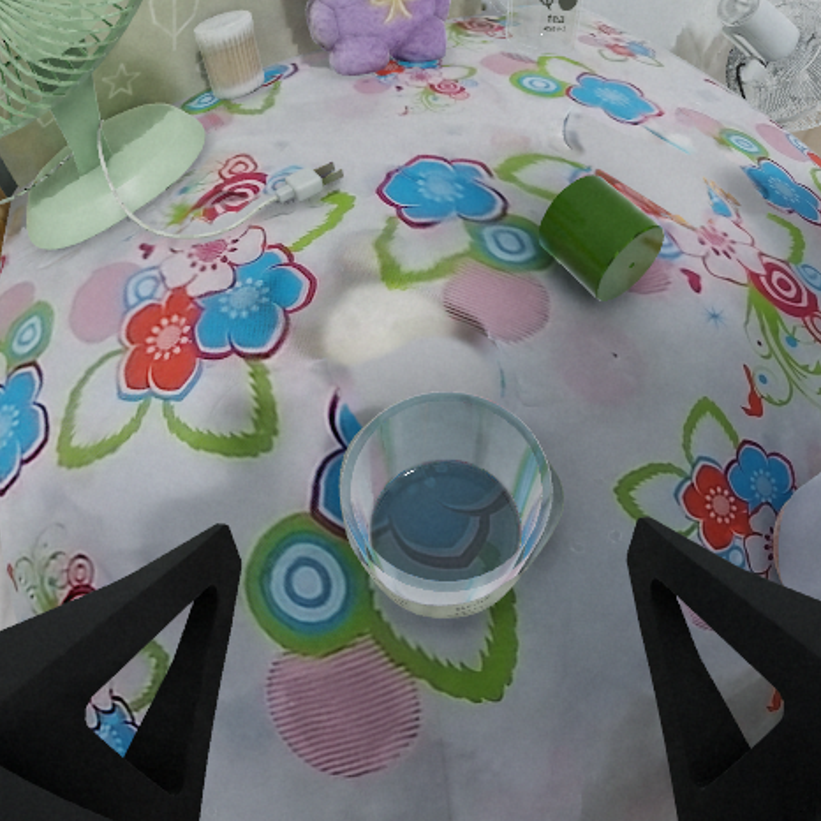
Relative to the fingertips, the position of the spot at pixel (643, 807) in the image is lower.
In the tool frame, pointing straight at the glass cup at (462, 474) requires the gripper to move down.
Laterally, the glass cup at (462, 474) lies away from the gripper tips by 12 millimeters to the right.
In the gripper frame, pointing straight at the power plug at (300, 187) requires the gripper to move up.
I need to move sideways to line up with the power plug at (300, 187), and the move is 84 millimeters to the left.
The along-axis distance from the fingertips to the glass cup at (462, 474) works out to 81 millimeters.
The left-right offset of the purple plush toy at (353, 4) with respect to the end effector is 70 millimeters to the left.
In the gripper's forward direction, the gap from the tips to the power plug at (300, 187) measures 233 millimeters.
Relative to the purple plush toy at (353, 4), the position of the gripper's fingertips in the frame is lower.
